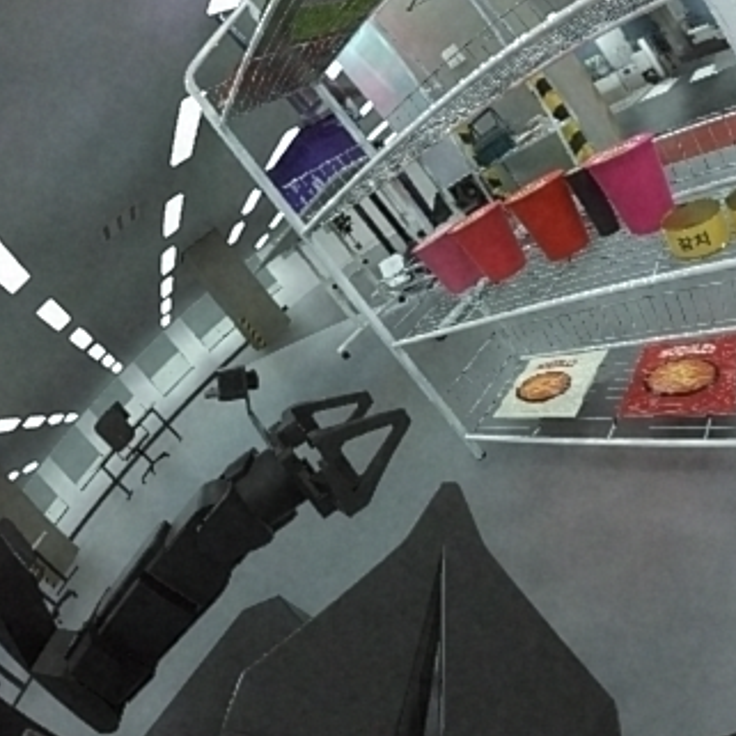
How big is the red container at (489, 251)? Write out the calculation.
Actual size: about 12.6 cm
Edge pixels: (472, 213), (511, 277)
Apparent size = sqrt((511 - 472)^2 + (277 - 213)^2) = 75 px
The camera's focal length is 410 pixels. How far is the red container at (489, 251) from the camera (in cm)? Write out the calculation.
Distance = focal length * actual size / apparent size = 410 * 12.6 / 75 = 68.9 cm
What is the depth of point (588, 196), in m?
0.517
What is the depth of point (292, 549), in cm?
108.1
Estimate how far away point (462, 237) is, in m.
0.649
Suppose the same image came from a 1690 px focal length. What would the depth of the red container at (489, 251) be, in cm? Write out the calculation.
Distance = focal length * actual size / apparent size = 1690 * 12.6 / 75 = 283.9 cm
